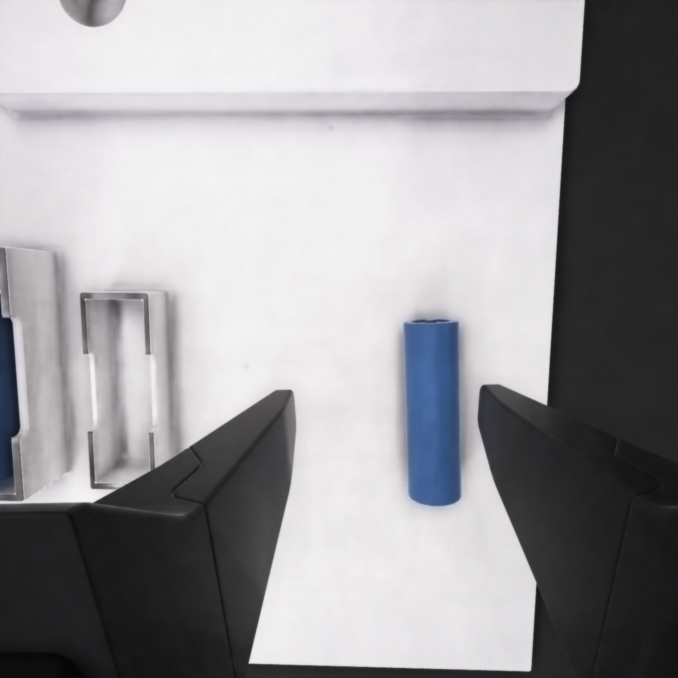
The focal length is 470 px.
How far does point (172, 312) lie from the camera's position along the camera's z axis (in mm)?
137

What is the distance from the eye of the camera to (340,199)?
0.434 ft

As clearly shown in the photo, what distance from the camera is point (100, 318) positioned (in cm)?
13.2

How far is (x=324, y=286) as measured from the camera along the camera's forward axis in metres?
0.14

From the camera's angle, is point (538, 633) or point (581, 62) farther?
point (538, 633)

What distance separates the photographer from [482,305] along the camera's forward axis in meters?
0.14

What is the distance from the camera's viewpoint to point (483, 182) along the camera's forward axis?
131mm

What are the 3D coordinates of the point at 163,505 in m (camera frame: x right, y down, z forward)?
(-0.022, 0.021, 0.059)

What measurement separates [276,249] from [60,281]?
0.06 metres

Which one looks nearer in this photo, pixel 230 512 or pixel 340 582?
pixel 230 512

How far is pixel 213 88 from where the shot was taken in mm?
117

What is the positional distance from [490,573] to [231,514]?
0.356ft

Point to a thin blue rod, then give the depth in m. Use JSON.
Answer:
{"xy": [430, 365], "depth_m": 0.122}

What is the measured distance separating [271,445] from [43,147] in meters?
0.11

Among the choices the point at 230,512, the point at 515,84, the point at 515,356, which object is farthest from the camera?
the point at 515,356

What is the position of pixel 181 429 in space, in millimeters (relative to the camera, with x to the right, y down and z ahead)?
(-47, 27, 141)

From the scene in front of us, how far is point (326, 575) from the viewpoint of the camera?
0.14 meters

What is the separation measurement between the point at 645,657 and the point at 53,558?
66 millimetres
